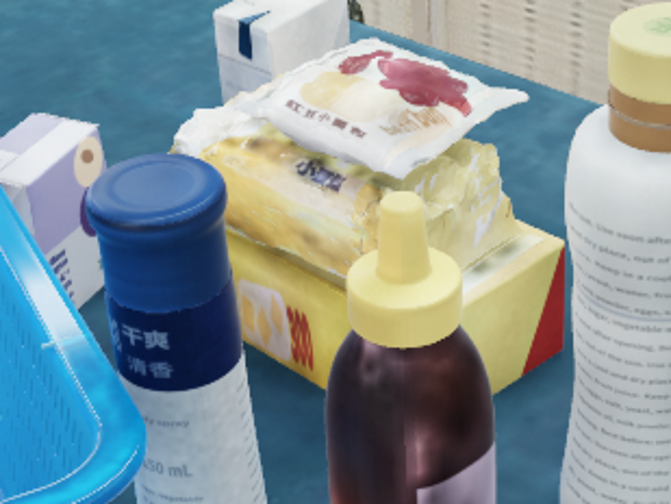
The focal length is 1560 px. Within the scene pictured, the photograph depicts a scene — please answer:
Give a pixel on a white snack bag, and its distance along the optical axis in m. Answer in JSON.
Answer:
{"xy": [368, 124], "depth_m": 0.655}

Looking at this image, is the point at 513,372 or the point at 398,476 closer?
the point at 398,476

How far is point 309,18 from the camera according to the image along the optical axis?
819mm

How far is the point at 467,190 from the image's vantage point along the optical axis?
0.675 meters

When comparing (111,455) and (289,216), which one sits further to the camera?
(289,216)

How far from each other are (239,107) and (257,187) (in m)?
0.037

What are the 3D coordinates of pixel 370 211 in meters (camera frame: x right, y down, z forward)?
(0.014, -0.017, 0.652)

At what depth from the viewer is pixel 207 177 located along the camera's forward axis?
0.537 m

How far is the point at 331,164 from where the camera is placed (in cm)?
67.4

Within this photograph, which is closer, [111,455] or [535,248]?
[111,455]

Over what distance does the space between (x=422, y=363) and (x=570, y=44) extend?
114.3 centimetres

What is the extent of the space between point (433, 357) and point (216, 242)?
0.084m

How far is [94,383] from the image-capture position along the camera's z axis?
56.2 centimetres

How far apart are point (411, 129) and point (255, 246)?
0.102 metres

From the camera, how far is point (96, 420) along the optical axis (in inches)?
21.47

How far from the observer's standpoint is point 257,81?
82.1 centimetres

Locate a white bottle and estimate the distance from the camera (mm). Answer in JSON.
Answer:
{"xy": [661, 489], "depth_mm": 585}

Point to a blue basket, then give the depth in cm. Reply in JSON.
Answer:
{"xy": [9, 311], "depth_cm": 63.9}

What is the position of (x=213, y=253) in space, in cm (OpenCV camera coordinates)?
(-4.2, 0.0, 53.7)

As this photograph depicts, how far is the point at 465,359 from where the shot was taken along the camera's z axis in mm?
539
